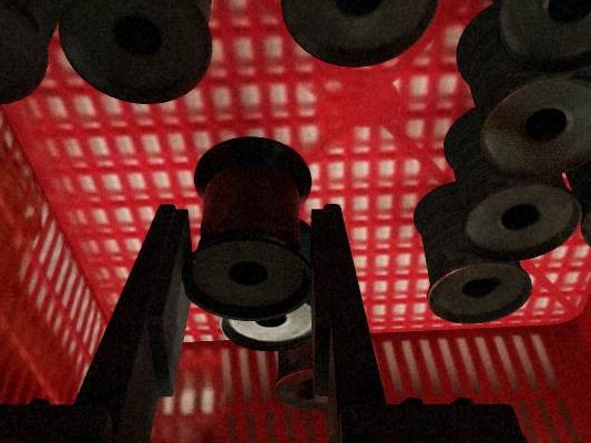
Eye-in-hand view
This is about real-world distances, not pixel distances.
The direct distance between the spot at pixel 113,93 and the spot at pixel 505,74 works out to 3 in.
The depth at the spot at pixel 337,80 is 7 in.
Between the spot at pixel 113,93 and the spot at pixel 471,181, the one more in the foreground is the spot at pixel 113,93.
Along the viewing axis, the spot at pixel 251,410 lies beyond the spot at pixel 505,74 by 4 in.
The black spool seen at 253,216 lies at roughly 6 in from the camera.
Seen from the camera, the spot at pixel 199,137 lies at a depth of 8 in.
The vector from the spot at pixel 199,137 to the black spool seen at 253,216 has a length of 2 in.
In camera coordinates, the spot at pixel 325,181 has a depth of 8 in.
